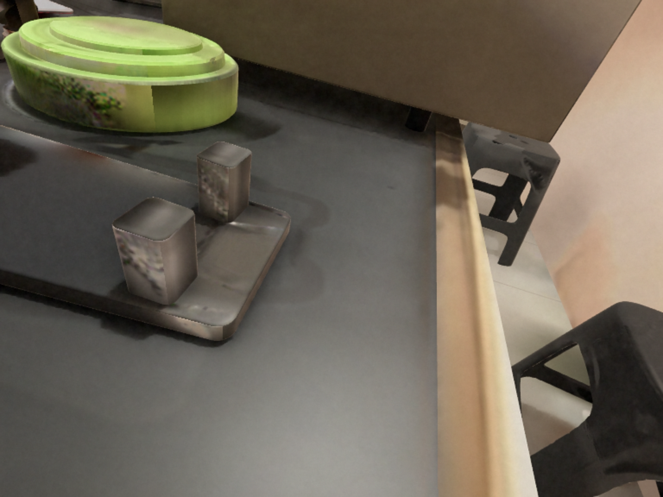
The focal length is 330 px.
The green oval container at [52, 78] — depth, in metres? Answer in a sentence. By my estimate, the green oval container at [52, 78] is 0.118 meters from the camera.
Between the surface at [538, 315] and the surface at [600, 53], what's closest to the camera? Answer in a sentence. Measured from the camera, the closer of the surface at [538, 315] and the surface at [600, 53] is the surface at [600, 53].
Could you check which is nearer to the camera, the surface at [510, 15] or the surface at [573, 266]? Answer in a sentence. Of the surface at [573, 266] and the surface at [510, 15], the one nearer the lens is the surface at [510, 15].
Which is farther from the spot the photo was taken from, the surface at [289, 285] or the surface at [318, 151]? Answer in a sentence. Of the surface at [289, 285] and the surface at [318, 151], the one sitting further away is the surface at [318, 151].
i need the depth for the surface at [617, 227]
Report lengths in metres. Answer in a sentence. The depth at the surface at [617, 227] is 1.174 meters.
